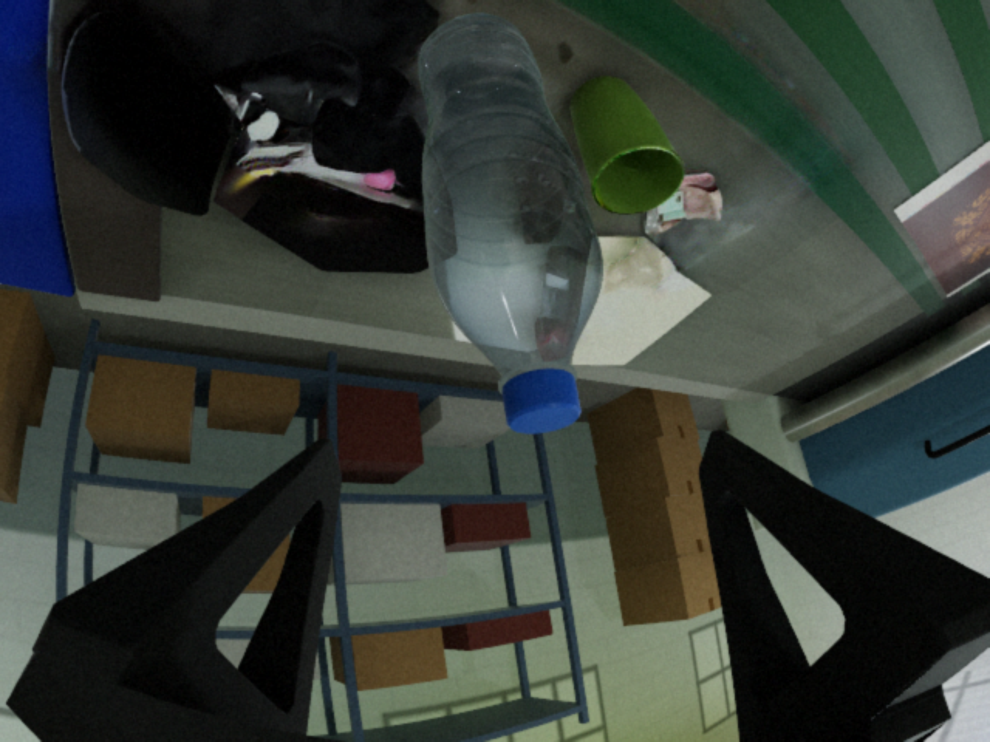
Current distance from fingertips to the clear water bottle at column 512, row 297, in centimeters? A rough figure will do.
10 centimeters
How far would the fingers have to move in a straight line to touch the green cup at column 625, row 172, in centimeters? A rough figure will do.
34 centimeters
Tell me whether the spot at pixel column 358, row 146 or the spot at pixel column 738, row 102 is closer to the end effector's fingertips.
The spot at pixel column 358, row 146
Which way is the spot at pixel column 648, row 198, left or right of the gripper jaws?
Right
How far should I advance the hand so its fingertips are level with the spot at pixel column 648, row 198, in centimeters? A rough figure will do.
30 centimeters
